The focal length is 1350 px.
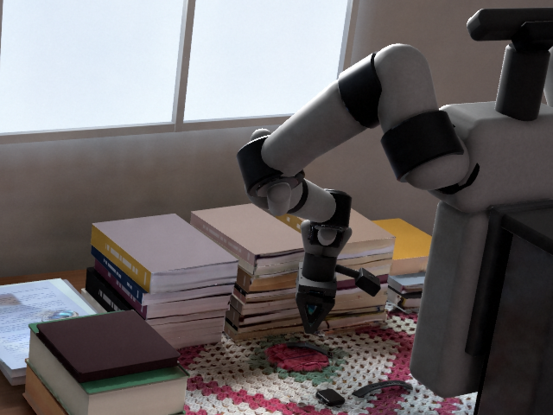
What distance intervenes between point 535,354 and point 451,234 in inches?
7.86

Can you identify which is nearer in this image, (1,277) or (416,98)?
(416,98)

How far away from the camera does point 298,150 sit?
1881 millimetres

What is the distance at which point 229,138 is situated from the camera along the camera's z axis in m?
2.844

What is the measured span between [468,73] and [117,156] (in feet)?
2.968

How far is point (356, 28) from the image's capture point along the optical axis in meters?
2.922

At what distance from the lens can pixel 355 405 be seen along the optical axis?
2248 mm

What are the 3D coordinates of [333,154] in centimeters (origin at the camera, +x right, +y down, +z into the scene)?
(12.6, -11.8, 301.3)

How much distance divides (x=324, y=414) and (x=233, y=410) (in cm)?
14.9

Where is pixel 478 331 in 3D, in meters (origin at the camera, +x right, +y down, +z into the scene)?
(0.279, 0.172, 1.876)

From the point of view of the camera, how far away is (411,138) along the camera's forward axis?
1749 millimetres

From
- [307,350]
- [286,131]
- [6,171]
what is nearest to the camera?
[286,131]

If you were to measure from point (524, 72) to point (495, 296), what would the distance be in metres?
0.311

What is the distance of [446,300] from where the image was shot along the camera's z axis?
74.23 inches

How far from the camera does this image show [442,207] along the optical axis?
1.875 metres

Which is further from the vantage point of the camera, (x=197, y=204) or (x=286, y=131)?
(x=197, y=204)

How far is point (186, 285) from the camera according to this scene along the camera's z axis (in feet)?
7.559
